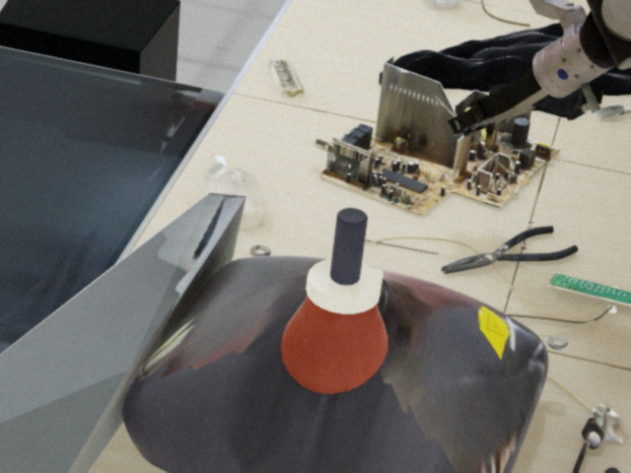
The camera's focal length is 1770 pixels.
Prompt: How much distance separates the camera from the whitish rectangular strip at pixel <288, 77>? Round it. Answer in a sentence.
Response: The z-distance from the camera to the whitish rectangular strip at pixel <288, 77> is 2.3 m.

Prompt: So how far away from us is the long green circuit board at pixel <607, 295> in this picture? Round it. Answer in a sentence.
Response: The long green circuit board at pixel <607, 295> has a depth from the camera of 2.0 m.

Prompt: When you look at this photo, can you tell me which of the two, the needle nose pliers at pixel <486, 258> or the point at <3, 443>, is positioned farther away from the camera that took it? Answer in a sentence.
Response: Depth comparison of the needle nose pliers at pixel <486, 258> and the point at <3, 443>: the farther is the needle nose pliers at pixel <486, 258>.

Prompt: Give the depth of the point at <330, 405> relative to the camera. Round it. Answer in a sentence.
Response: In camera coordinates, the point at <330, 405> has a depth of 1.6 m.

